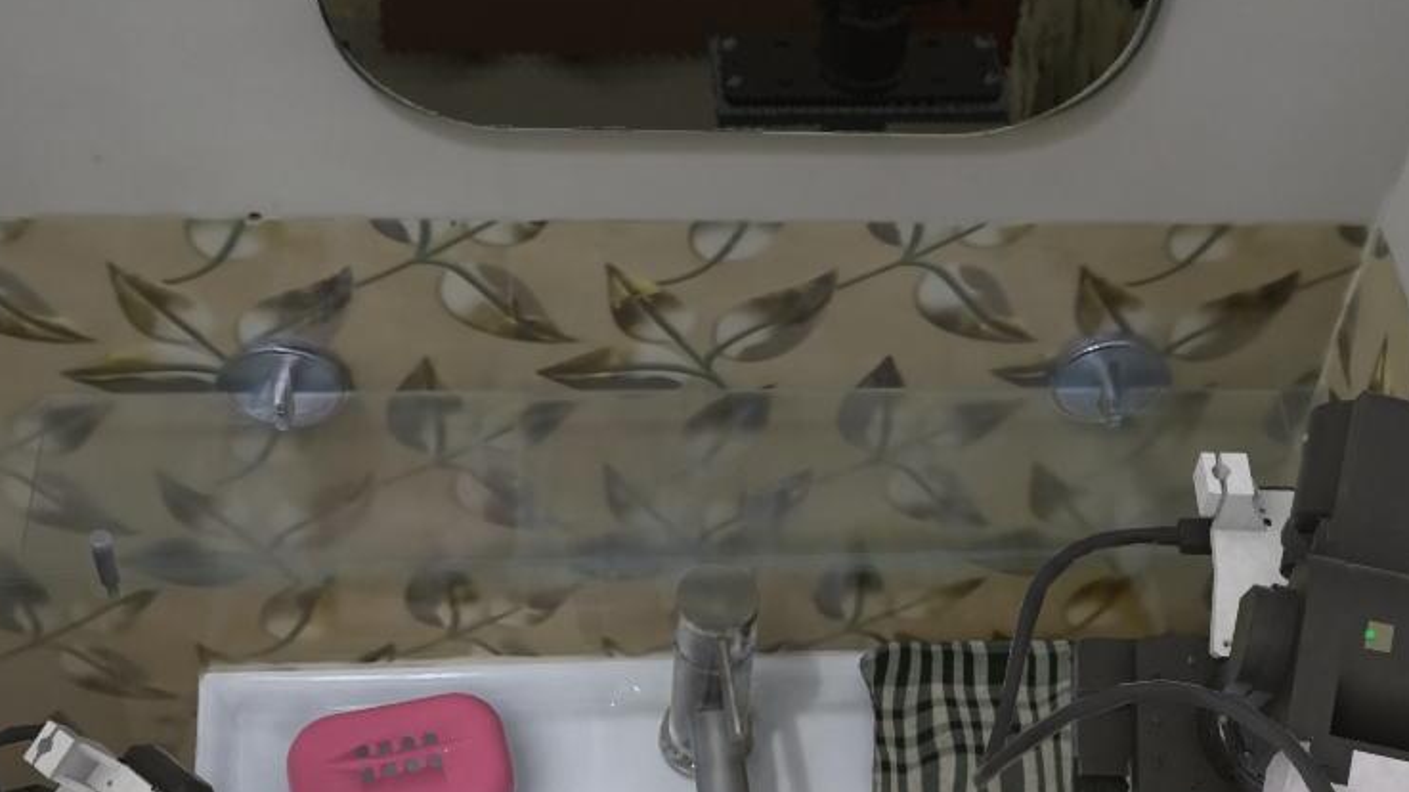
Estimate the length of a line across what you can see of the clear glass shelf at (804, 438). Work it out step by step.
True span ≈ 60.5 cm
Edges: (32, 481), (1286, 412)
Span in the image = √((1286 - 32)² + (481 - 412)²) = 1256 px
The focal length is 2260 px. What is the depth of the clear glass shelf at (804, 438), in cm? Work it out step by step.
Distance = focal length · true span / span in the image = 2260 · 60.5 / 1256 = 108.9 cm
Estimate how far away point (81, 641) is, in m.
1.232
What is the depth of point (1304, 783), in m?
0.659
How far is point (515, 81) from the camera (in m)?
0.943
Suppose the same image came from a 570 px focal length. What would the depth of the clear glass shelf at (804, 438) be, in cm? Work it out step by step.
Distance = focal length · true span / span in the image = 570 · 60.5 / 1256 = 27.5 cm
